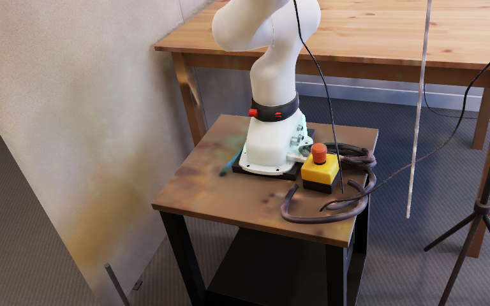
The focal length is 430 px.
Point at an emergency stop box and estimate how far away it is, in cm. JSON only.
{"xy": [323, 169], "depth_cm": 98.6}
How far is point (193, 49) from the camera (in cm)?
144.0
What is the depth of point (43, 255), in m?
1.794
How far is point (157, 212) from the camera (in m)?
1.669
